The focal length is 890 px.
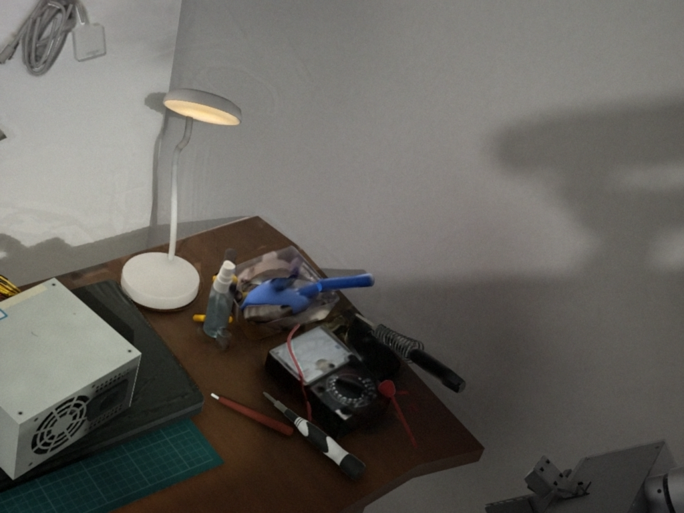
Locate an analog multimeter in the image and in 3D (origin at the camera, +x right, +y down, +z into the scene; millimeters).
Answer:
(352, 401), at (13, 179, 1103)

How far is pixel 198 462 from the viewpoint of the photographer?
1.009 metres

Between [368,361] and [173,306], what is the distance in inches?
10.83

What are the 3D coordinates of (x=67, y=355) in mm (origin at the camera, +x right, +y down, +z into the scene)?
(-288, 104, 934)

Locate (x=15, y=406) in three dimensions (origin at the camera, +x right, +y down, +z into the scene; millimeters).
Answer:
(-317, 146, 867)

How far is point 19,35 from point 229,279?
0.484 m

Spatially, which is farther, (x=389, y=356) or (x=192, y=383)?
(x=389, y=356)

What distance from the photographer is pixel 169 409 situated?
103.3 centimetres

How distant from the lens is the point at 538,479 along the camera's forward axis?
0.767 meters

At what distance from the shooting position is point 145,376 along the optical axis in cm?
106.0

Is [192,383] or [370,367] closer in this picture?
[192,383]

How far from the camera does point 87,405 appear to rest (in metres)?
0.944

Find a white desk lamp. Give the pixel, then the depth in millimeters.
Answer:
(155, 291), 1206 millimeters

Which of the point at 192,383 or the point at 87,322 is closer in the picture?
the point at 87,322

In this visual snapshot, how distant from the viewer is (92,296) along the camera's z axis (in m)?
1.134

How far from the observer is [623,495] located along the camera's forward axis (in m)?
0.715

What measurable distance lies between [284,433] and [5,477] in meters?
0.320

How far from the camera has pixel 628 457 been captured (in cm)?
79.2

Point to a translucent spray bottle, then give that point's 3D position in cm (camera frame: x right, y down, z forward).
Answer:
[218, 314], at (-16.2, 7.6, 116.7)

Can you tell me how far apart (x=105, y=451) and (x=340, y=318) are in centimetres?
40.8
